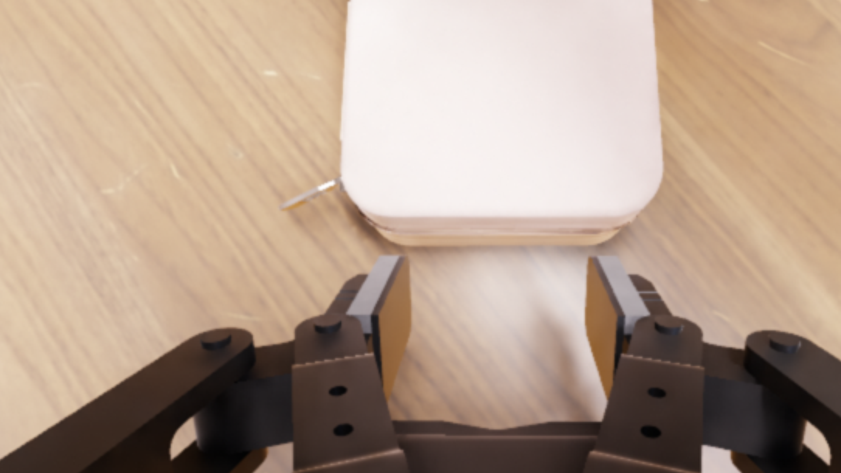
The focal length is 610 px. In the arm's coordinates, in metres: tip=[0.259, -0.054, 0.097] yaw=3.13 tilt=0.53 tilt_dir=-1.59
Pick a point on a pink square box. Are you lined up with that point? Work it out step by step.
Pink square box: pixel (477, 104)
Going straight down, the gripper lands at: (497, 317)
Error right in the image ≈ -0.007 m
Error up in the image ≈ 0.061 m
Image right, in the arm's axes = (cos(yaw), sin(yaw)) = (cos(3.13), sin(3.13)) = (-1.000, 0.012)
Image up, in the arm's axes = (-sin(yaw), cos(yaw)) = (-0.012, -1.000)
Move = error right × image right + error up × image up = -0.007 × (-1.000, 0.012) + 0.061 × (-0.012, -1.000) = (0.006, -0.061) m
New position = tip + move = (0.259, -0.054) + (0.006, -0.061) = (0.265, -0.115) m
Distance to move = √(0.006² + (-0.061)²) = 0.061 m
Lined up (within 0.02 m)? 0.061 ≥ 0.02, so no
